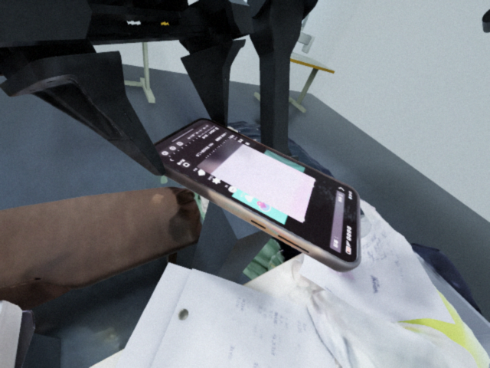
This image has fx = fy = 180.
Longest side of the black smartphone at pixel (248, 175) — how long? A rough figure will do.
About 0.17 m
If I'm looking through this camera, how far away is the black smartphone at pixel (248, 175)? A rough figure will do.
About 0.14 m
